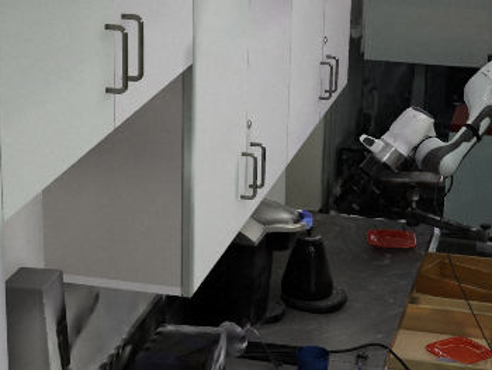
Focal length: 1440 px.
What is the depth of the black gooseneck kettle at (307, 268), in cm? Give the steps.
Real size ≈ 15.8 cm
Endpoints: (307, 243), (307, 300)
Apparent size = 300 − 243 = 57 px
Depth = focal length × real size / apparent size = 1440 × 15.8 / 57 = 399.2 cm
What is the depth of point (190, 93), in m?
2.79
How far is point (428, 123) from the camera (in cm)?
394.8
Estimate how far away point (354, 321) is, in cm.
394.0
